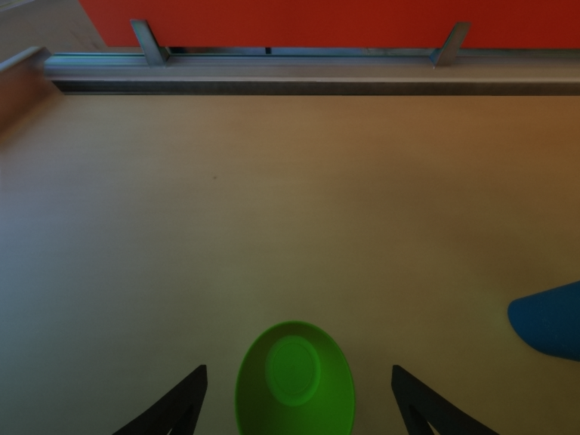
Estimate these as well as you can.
Prompt: At what distance from the camera does the point at (461, 245) appear? Give it in meters. Format: JSON
Response: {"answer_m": 0.260}

Prompt: Under 0.2m from the camera, the point at (467, 146)? Format: JSON
Response: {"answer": false}

Prompt: Find the distance between the point at (499, 73) and the camera. Give it in meters. Format: JSON
Response: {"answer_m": 0.453}

Prompt: Need the farther of the point at (404, 167) and the point at (537, 44) from the camera. Format: JSON
Response: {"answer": "point at (537, 44)"}

Prompt: Find the distance between the point at (461, 245) and the point at (404, 167). Give it in meters. Format: JSON
Response: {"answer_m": 0.155}

Prompt: Say the depth of the point at (34, 298). Give it in meters. Format: JSON
Response: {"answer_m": 0.222}

Prompt: distance the point at (467, 146) and the point at (499, 73)
Give it in meters. Format: JSON
Response: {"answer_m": 0.276}

